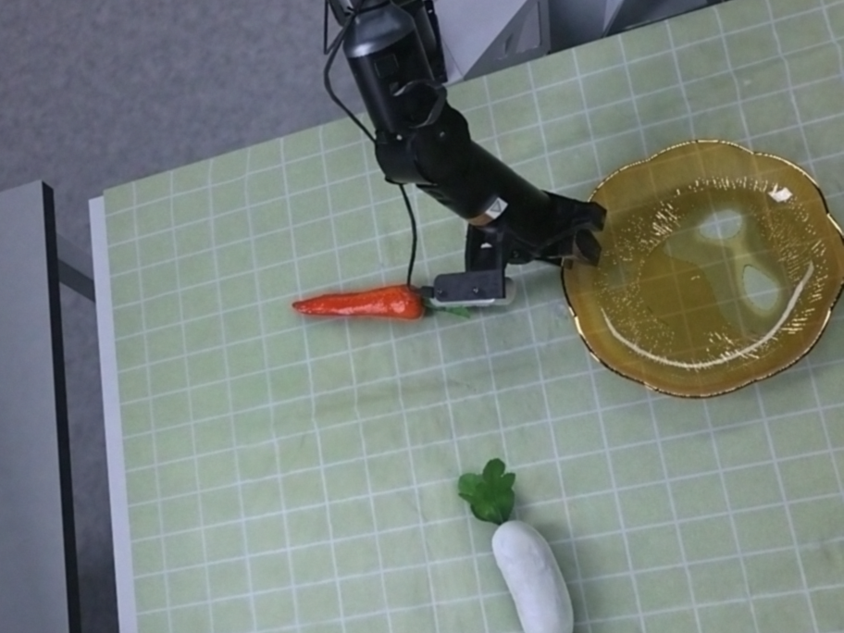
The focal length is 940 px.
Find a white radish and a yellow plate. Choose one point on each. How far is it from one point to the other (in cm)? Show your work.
White radish: pixel (522, 544), depth ≈ 84.7 cm
Yellow plate: pixel (660, 322), depth ≈ 89.8 cm
Offset across the image ≈ 25.0 cm
Depth offset = 89.8 - 84.7 = 5.1 cm
Total distance = √(offset across the image² + depth offset²) = √(25.0² + 5.1²) = 25.5 cm
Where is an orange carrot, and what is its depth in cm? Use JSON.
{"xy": [415, 306], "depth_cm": 94.5}
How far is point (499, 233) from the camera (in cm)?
80.5
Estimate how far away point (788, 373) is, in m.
0.859
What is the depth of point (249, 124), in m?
1.977
